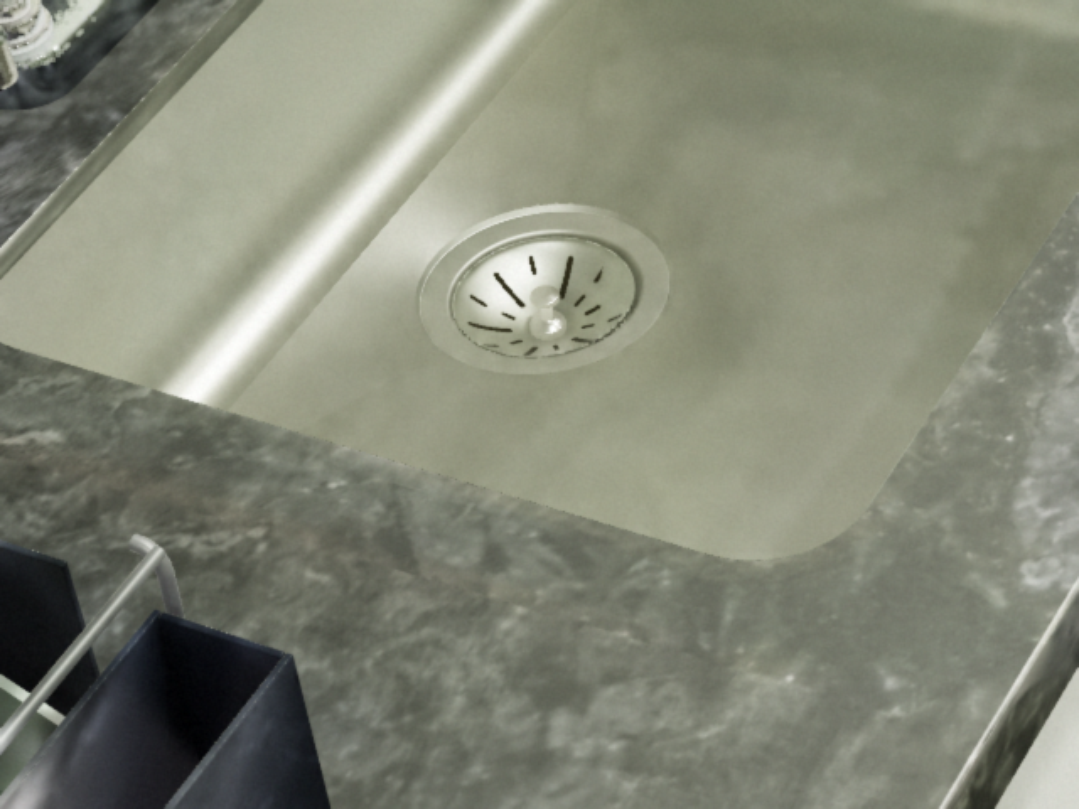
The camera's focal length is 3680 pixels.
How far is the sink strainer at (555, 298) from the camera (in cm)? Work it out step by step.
Actual size: about 8.4 cm
Edges: (453, 298), (635, 298)
Apparent size = 635 - 453 = 182 px
Depth = focal length * actual size / apparent size = 3680 * 8.4 / 182 = 169.8 cm
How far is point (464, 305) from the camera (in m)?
1.69
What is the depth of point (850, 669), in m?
1.27
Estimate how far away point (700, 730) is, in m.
1.26
